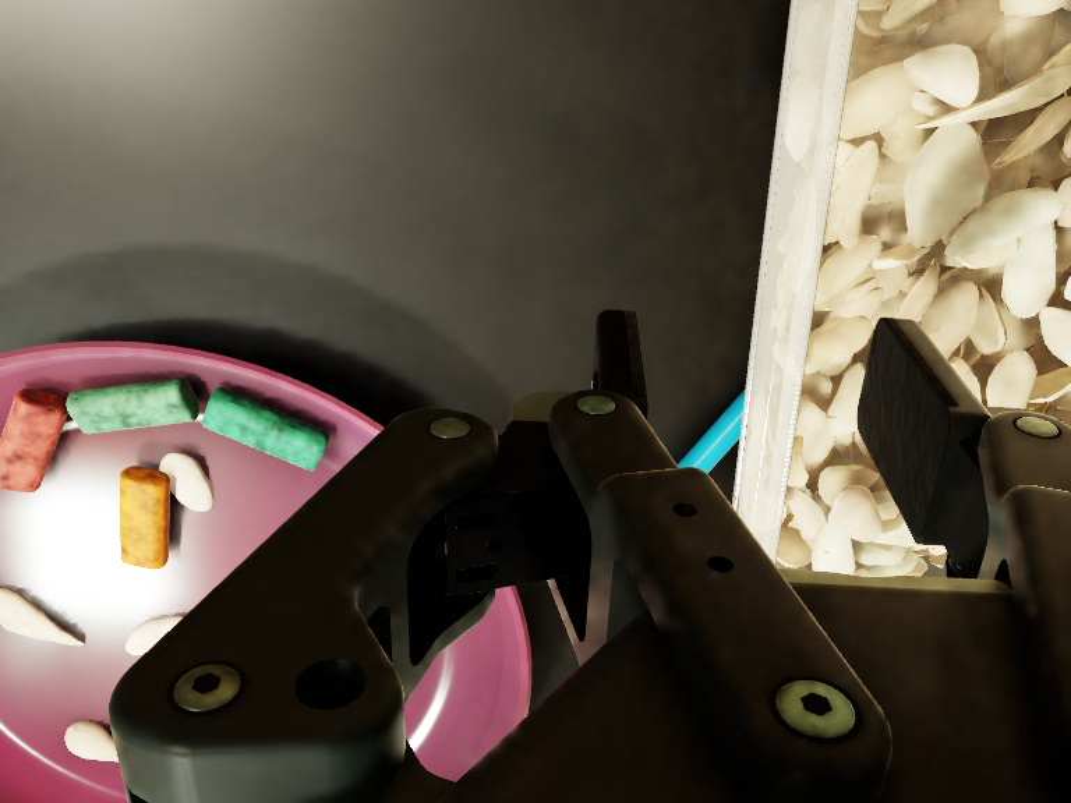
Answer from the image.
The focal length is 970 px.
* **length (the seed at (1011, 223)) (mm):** 21
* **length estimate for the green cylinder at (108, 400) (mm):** 29
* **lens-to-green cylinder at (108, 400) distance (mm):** 226
